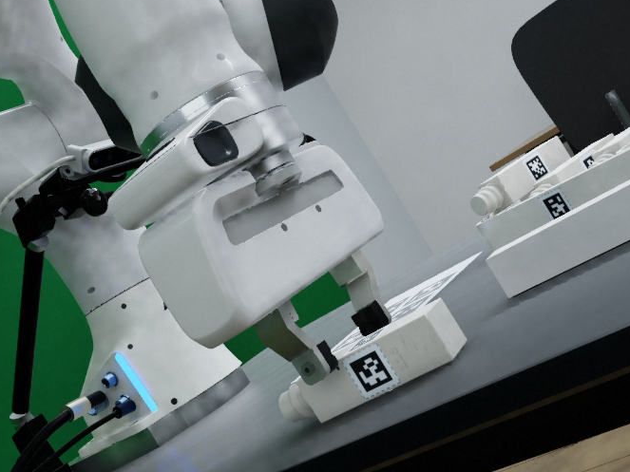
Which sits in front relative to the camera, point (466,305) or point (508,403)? point (508,403)
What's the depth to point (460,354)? 18.4 inches
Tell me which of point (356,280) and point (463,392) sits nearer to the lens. point (463,392)
